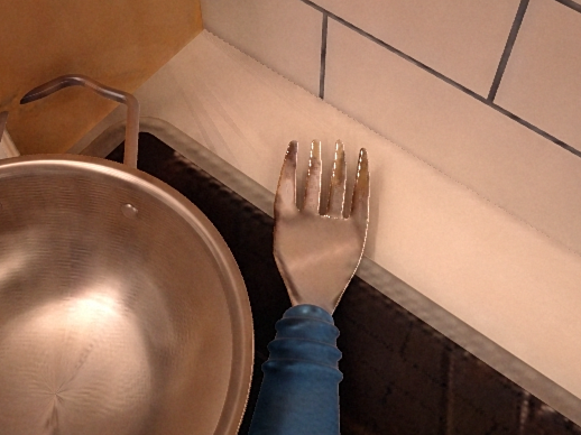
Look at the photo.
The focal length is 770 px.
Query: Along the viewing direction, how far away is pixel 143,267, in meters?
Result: From the lens, pixel 143,267 is about 0.191 meters away.
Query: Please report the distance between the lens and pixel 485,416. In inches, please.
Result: The camera sees pixel 485,416 at a depth of 7.1 inches.
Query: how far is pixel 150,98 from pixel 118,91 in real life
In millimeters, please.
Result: The direct distance between pixel 118,91 and pixel 150,98 works out to 37 millimeters.
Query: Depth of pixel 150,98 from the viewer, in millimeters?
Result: Pixel 150,98 has a depth from the camera of 233 millimeters.
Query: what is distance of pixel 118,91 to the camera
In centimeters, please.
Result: Measured from the camera, pixel 118,91 is 19.6 centimeters away.
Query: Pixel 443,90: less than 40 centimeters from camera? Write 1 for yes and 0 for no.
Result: 1
